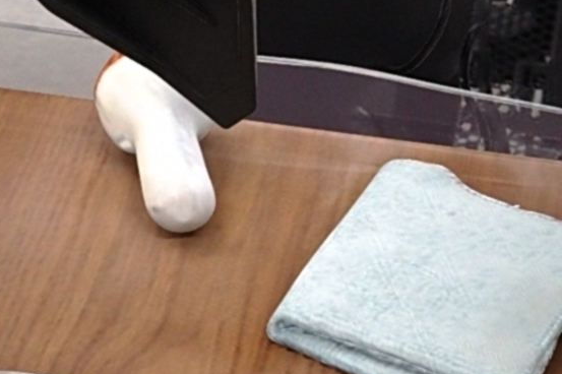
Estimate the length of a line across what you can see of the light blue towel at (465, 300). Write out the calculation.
Physical size ≈ 9.8 cm
Opposite edges: (326, 239), (557, 340)
Size in pixels = √((557 - 326)² + (340 - 239)²) = 252 px
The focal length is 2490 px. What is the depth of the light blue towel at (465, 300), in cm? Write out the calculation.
Distance = focal length · physical size / size in pixels = 2490 · 9.8 / 252 = 96.8 cm
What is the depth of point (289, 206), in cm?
98.8
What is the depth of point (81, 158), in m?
1.011
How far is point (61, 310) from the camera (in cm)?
93.2
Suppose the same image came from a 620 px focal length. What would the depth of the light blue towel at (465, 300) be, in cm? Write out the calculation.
Distance = focal length · physical size / size in pixels = 620 · 9.8 / 252 = 24.1 cm
